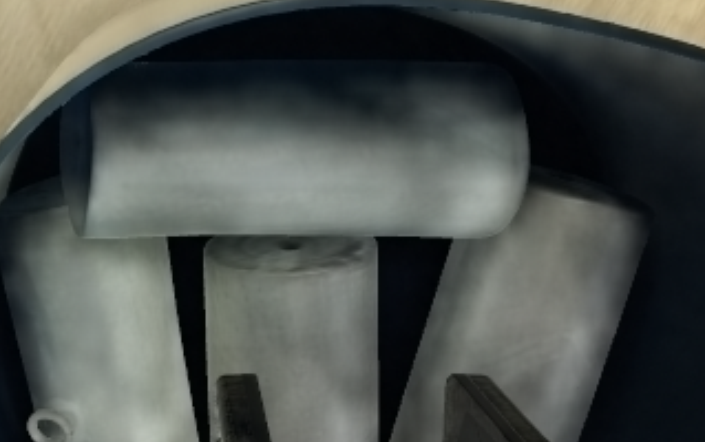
Between the point at (531,204) and the white cylinder at (390,146), the distance is 0.033 metres.
Between the point at (372,91) and the point at (571,213), the distance is 0.044 metres.
Between the point at (104,401) and the point at (359,135), the distance is 0.066 metres.
Between the point at (184,266) and the point at (509,383), the distance is 0.067 metres.
From where the picture was taken, the white cylinder at (390,146) is about 0.164 metres away.
Looking at the point at (359,135) and the point at (509,383), the camera sits closer to the point at (359,135).
